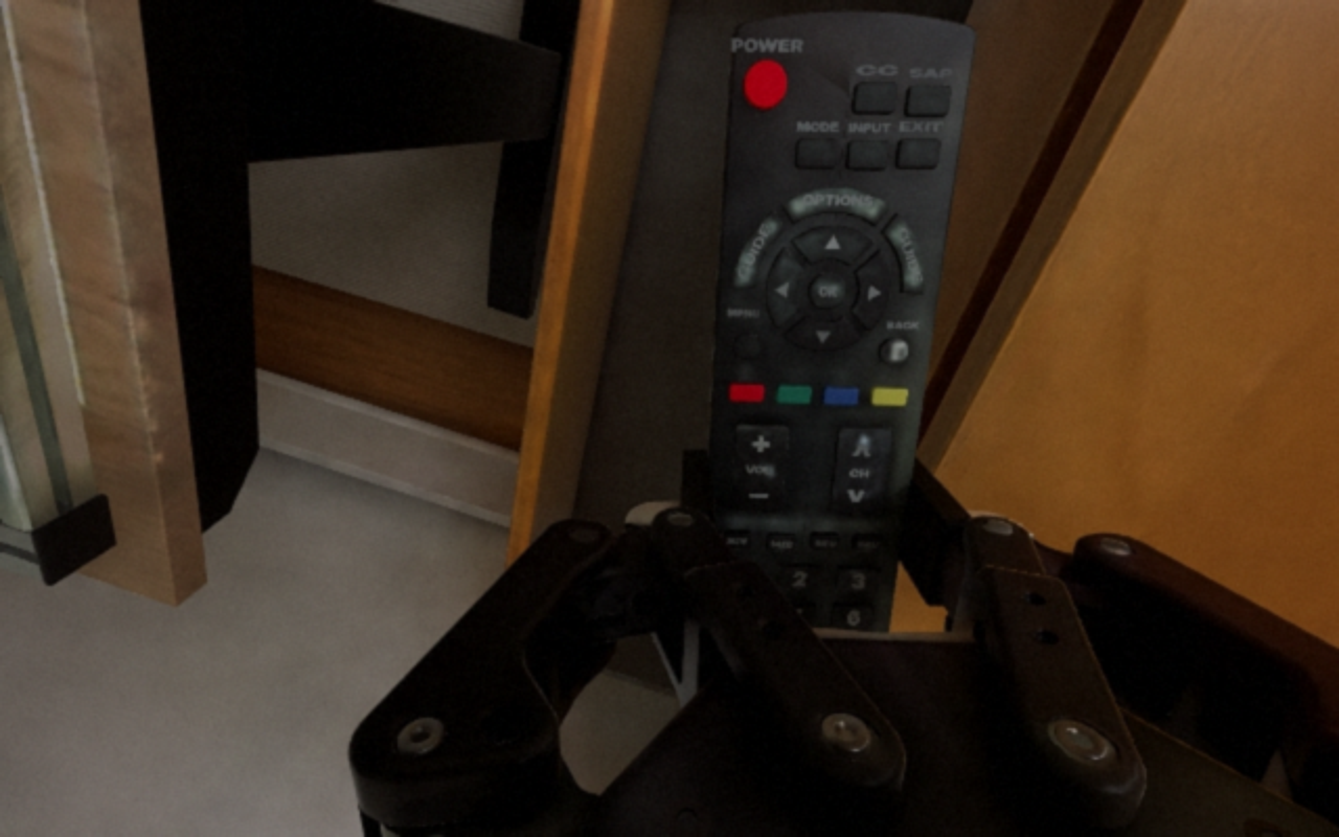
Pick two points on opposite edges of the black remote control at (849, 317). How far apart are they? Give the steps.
Real size ~ 4.8 cm
Endpoints: (715, 298), (932, 330)
Apparent size = sqrt((932 - 715)**2 + (330 - 298)**2) = 219 px
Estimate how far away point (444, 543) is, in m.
0.960
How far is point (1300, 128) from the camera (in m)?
0.139
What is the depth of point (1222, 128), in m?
0.141
